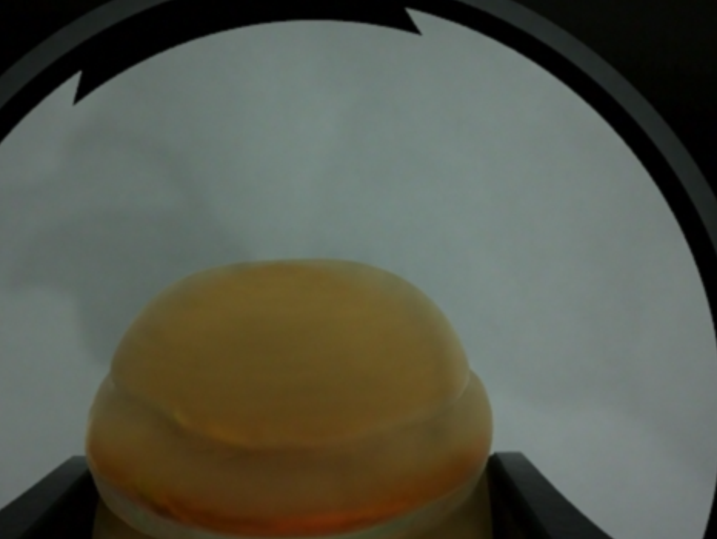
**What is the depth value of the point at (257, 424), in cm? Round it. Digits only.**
10

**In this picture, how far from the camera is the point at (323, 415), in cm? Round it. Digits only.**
10

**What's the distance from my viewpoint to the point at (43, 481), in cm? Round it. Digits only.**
11

